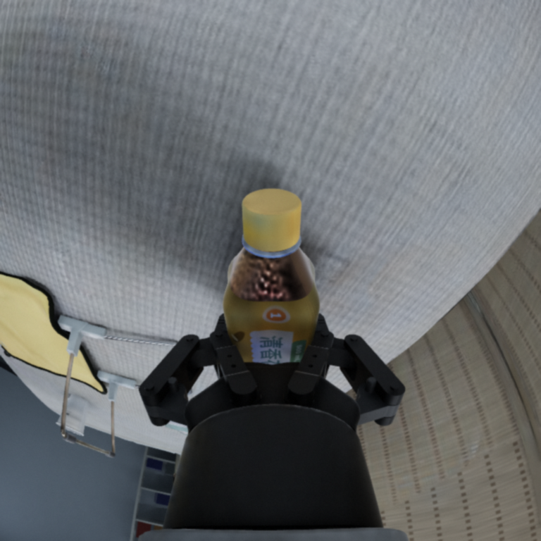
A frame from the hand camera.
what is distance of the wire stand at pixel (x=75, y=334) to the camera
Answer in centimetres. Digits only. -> 25.7
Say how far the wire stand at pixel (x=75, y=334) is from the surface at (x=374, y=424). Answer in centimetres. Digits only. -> 69.2
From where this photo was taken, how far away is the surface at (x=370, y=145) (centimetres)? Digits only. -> 14.3
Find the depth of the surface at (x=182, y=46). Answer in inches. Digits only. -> 4.2
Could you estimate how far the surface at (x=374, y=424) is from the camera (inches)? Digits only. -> 24.1
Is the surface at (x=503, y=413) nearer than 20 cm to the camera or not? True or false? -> false
